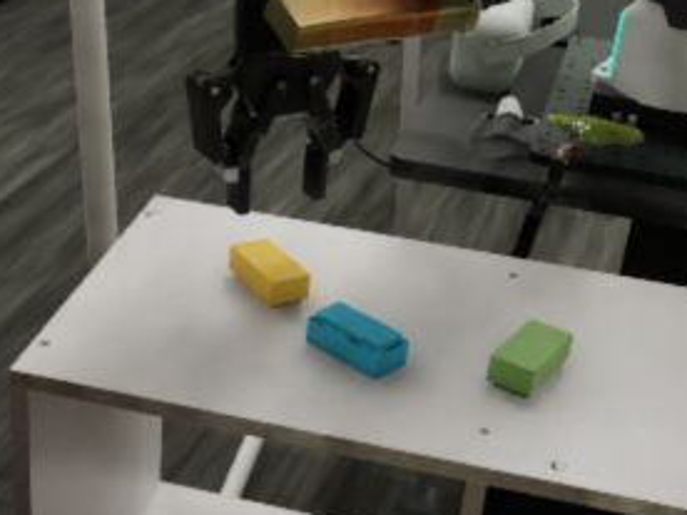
Prompt: i need the depth for the blue toy brick @ <352, 339>
Measure in millimetres.
Response: 852 mm.

Prompt: From the camera's point of view, which is nearer: point <252, 359> or point <23, 334>?
Response: The nearer one is point <252, 359>.

Prompt: Looking at this photo, is point <125, 352> or point <611, 1> farther from where the picture was taken?
Response: Point <611, 1>, it's more distant.

